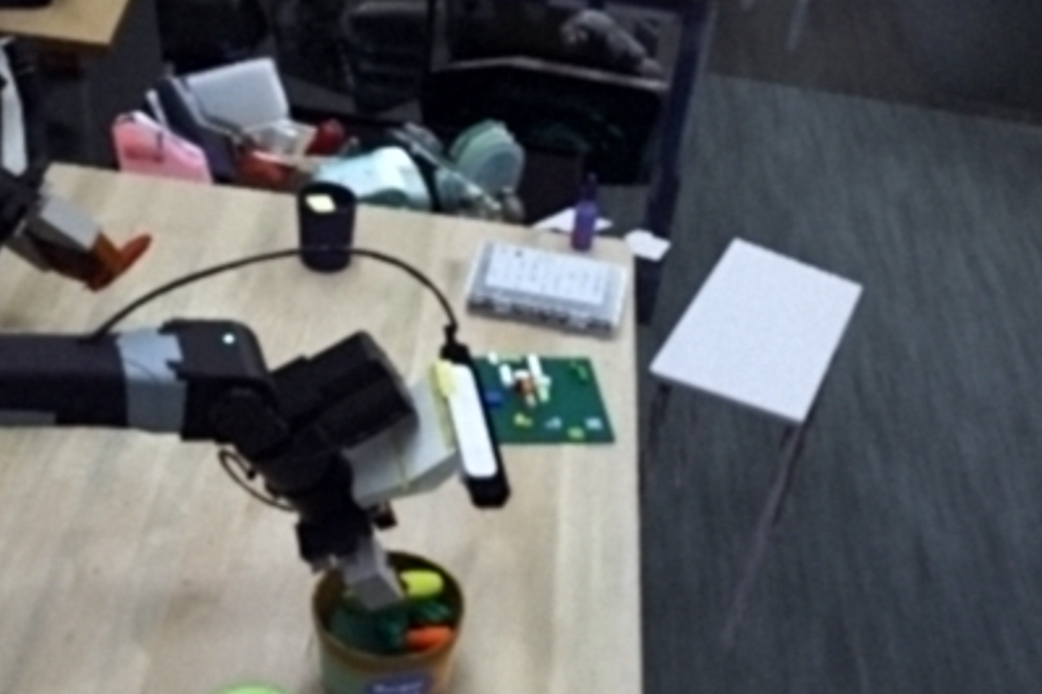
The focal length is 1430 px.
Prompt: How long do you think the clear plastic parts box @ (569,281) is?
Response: 0.6 feet

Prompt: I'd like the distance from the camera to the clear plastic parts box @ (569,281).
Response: 5.9 feet

